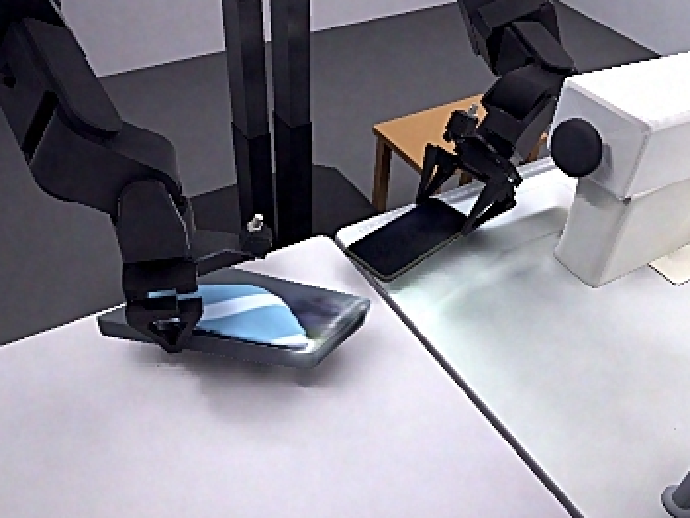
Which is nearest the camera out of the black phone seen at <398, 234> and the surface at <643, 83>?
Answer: the surface at <643, 83>
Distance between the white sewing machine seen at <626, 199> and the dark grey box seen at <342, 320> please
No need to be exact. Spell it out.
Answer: thirty-three centimetres
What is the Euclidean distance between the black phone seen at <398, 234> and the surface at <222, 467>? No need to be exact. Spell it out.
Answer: thirty-six centimetres
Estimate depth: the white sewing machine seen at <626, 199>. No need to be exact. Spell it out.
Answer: seventy centimetres
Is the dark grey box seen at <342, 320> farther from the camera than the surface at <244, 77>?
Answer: no
